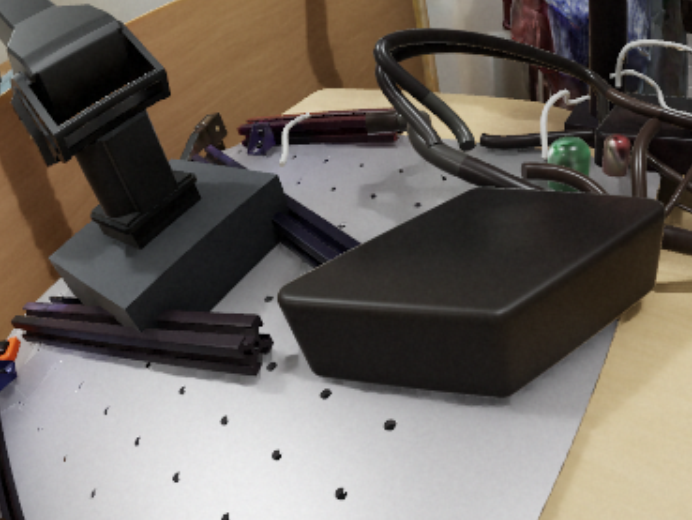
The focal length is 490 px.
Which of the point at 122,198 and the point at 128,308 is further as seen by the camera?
the point at 122,198

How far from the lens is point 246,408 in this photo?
25.2cm

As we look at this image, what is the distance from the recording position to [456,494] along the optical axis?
187 millimetres

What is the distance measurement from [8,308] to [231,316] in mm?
374

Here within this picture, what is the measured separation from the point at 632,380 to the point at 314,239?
205mm

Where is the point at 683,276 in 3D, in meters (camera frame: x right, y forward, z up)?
(0.212, 0.260, -0.008)

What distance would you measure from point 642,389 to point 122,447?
0.28 metres

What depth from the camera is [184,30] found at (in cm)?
64.6

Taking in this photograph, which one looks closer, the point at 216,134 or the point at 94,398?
the point at 94,398

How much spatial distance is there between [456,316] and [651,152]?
24.3 cm

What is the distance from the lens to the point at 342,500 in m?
0.20

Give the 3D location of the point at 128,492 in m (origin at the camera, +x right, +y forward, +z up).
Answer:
(-0.119, 0.226, -0.120)

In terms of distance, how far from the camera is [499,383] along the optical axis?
0.21 meters

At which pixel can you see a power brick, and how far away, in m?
(434, 303), 0.196 m

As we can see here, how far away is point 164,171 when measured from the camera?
310 millimetres

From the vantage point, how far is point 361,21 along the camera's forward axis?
3.502ft

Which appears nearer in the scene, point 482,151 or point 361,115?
point 482,151

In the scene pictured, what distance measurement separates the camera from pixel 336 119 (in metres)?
0.44
